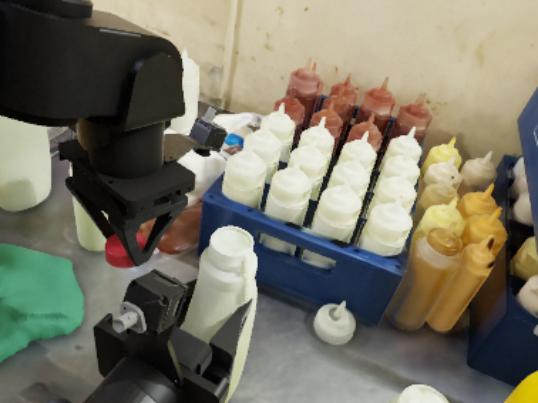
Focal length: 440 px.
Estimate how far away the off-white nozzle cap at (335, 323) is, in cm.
61.2
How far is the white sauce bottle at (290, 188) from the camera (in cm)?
60.3
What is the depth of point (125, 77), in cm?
28.7
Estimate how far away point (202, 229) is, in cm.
62.1
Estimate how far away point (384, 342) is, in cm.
59.7
